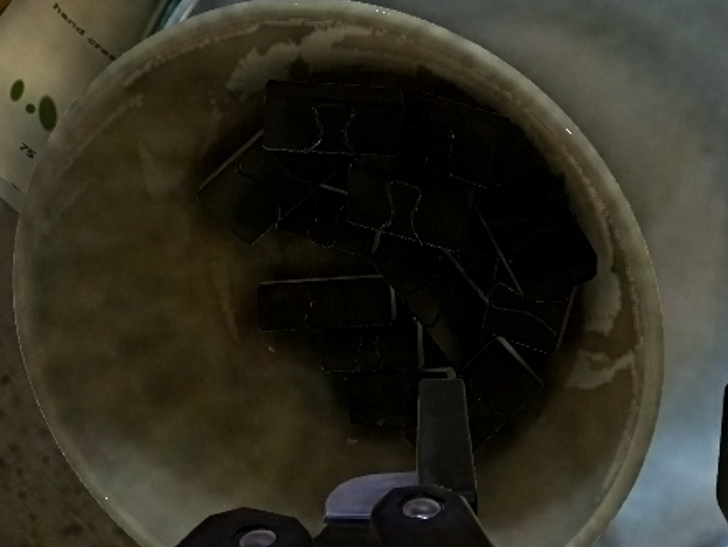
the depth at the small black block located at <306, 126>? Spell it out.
twenty-six centimetres
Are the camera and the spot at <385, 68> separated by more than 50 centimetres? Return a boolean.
false
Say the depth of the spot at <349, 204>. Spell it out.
twenty-eight centimetres
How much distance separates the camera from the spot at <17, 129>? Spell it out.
thirty-four centimetres
